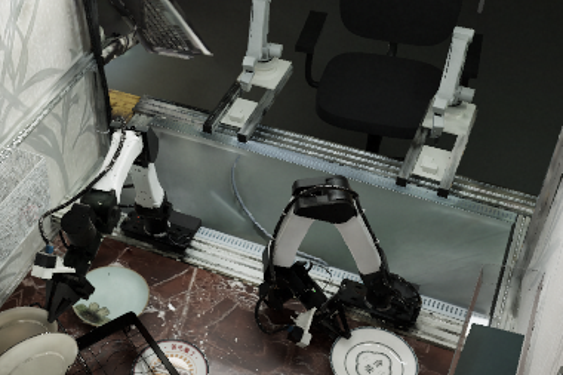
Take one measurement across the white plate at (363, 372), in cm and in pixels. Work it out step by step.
Real size ~ 19.8 cm
Opposite edges: (330, 362), (417, 362)
Apparent size = 417 - 330 = 87 px
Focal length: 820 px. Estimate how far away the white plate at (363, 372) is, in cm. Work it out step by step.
Depth = focal length * real size / apparent size = 820 * 19.8 / 87 = 186.6 cm
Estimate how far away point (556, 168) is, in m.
1.86
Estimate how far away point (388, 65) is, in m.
3.30
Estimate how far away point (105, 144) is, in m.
2.47
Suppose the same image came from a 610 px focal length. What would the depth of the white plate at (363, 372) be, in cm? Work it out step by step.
Depth = focal length * real size / apparent size = 610 * 19.8 / 87 = 138.8 cm
